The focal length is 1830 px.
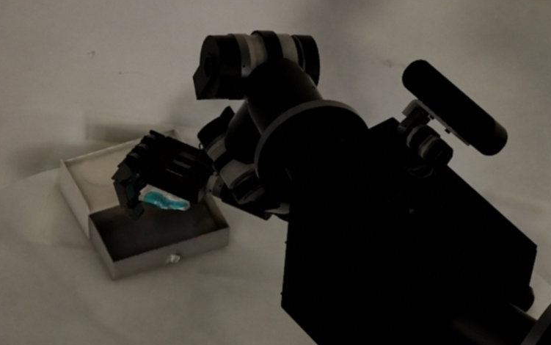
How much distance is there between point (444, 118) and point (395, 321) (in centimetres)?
27.6

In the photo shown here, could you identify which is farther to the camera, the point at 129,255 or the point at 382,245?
the point at 129,255

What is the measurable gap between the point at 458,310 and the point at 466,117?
0.800 ft

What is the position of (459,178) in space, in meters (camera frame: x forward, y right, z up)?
(2.387, 0.240, -0.007)

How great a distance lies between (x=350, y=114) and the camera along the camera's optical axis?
250.9 cm

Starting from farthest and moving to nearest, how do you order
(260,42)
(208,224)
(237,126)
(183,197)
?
1. (208,224)
2. (183,197)
3. (237,126)
4. (260,42)

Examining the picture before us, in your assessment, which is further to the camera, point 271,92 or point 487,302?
point 271,92

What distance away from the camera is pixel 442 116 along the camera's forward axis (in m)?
2.242

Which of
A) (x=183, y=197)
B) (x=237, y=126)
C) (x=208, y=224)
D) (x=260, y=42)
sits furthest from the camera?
(x=208, y=224)

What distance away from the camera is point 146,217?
3.513 meters

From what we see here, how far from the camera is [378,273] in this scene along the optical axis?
7.597 feet

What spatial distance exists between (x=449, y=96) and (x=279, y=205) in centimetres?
83.8

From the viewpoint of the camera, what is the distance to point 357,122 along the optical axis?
2521 mm

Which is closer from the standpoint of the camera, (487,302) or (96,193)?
(487,302)

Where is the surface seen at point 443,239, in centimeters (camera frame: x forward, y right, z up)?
(230.7, 21.1, -8.4)

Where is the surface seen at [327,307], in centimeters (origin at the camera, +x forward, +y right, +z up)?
(246.6, 7.0, -18.2)

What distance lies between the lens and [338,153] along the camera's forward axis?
2.406 m

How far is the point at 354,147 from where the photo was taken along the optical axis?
2.416m

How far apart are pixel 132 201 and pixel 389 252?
1.166 m

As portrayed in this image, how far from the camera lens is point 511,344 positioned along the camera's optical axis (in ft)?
7.426

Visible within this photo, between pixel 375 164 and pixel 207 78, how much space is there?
0.383 meters

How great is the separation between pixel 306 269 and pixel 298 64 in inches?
13.34

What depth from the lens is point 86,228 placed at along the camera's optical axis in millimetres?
3475
